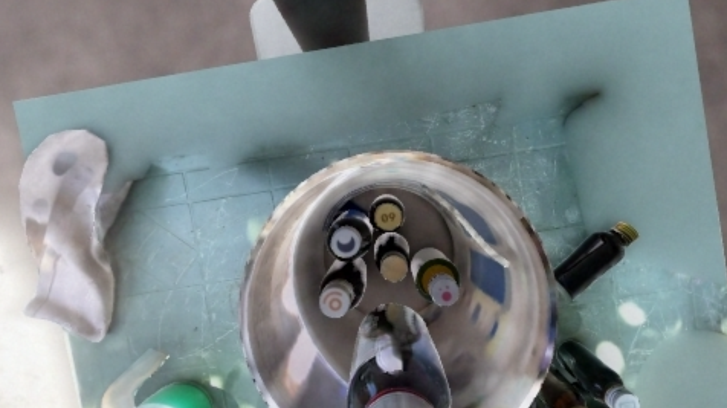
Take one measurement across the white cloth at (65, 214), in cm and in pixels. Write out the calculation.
Real size ≈ 25.0 cm
Edge pixels: (62, 131), (70, 331)
Size in the image = √((70 − 62)² + (331 − 131)²) = 200 px
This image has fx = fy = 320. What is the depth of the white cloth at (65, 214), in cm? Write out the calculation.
Depth = focal length × real size ÷ size in the image = 320 × 25.0 ÷ 200 = 40.0 cm
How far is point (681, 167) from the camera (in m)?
0.446
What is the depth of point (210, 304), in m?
0.435
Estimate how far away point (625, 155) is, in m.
0.443
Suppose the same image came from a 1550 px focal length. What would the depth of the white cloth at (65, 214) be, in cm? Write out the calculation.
Depth = focal length × real size ÷ size in the image = 1550 × 25.0 ÷ 200 = 193.8 cm
